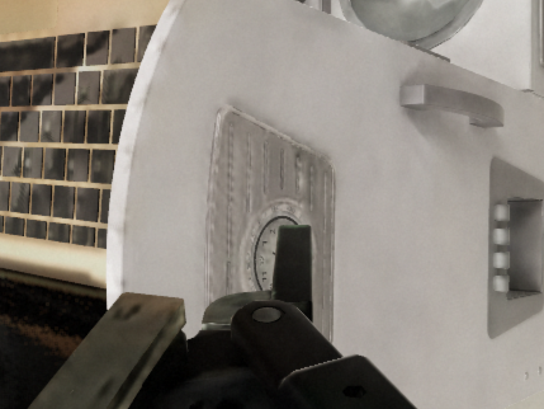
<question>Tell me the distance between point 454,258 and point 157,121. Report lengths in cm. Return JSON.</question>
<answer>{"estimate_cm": 28.1}</answer>
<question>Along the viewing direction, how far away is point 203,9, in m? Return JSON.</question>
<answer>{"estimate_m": 0.334}</answer>
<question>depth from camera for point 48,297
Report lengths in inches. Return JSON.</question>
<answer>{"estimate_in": 14.9}</answer>
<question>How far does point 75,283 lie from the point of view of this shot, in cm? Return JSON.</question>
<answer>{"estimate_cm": 38.5}</answer>
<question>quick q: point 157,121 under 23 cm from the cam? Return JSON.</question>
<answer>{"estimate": false}</answer>
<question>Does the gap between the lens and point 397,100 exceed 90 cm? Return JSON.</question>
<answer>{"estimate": false}</answer>
